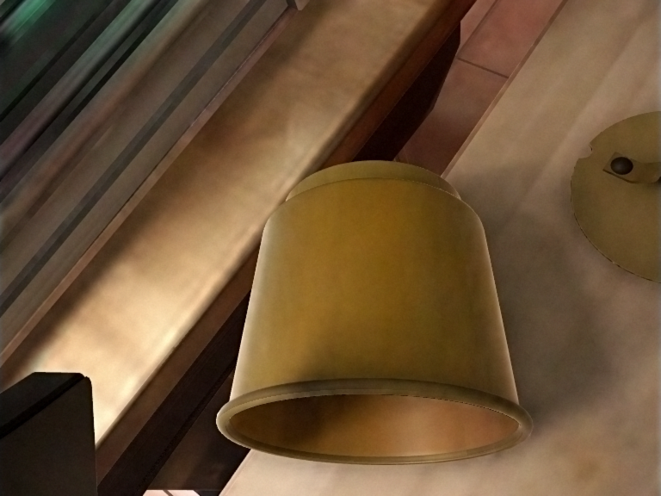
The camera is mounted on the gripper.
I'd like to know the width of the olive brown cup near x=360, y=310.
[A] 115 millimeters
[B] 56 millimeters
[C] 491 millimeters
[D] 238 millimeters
B
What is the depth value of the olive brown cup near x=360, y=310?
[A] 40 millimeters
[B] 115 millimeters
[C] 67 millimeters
B
